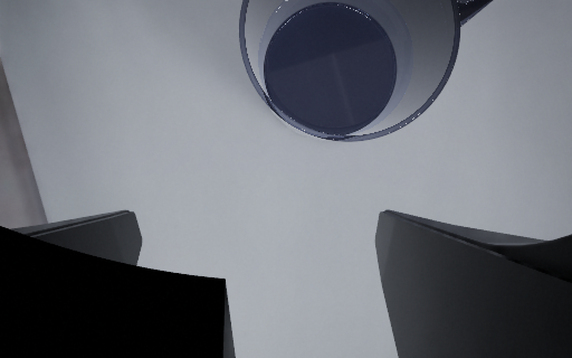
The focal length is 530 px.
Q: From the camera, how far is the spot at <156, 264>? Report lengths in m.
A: 0.279 meters
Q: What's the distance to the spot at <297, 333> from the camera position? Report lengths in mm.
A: 281 millimeters
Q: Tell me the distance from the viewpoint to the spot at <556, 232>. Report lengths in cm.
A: 27.6 centimeters
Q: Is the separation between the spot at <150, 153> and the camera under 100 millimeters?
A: nope
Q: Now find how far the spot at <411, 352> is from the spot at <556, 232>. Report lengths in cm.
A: 20.9 centimeters
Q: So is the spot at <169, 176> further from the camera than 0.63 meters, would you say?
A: nope
